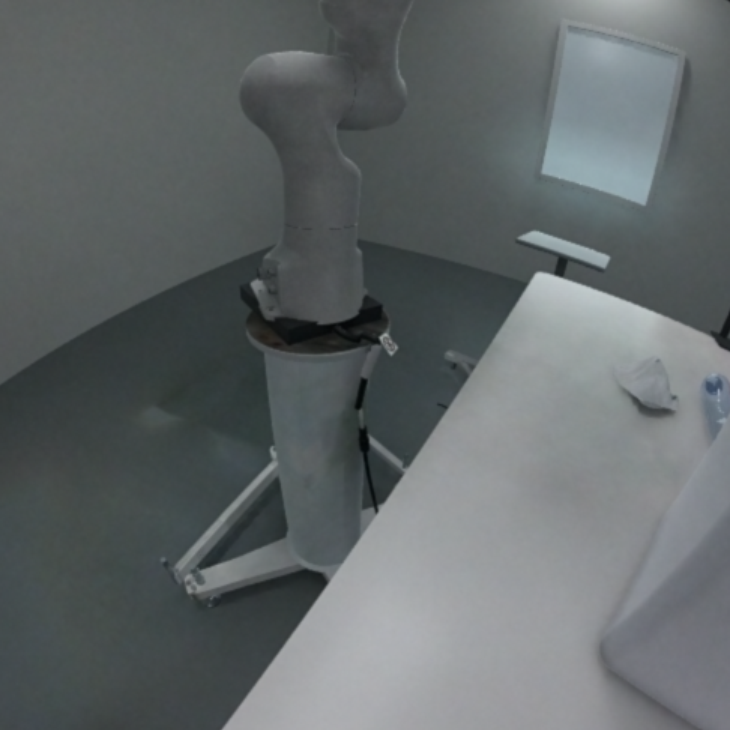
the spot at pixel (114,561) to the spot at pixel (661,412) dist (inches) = 55
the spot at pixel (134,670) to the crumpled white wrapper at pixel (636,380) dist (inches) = 50
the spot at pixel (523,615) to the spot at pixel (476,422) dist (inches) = 9
